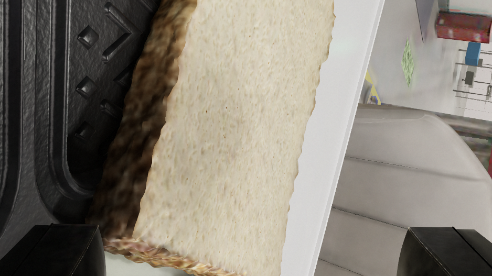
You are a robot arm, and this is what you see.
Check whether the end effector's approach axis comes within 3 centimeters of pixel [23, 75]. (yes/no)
No.

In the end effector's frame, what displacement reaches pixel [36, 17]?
4.5 centimeters to the left, 4.8 centimeters up and 2.2 centimeters forward.

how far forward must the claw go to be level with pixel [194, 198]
Approximately 4.5 centimeters.

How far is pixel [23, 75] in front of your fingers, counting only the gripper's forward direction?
Approximately 1.7 centimeters.

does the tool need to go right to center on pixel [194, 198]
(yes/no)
No.

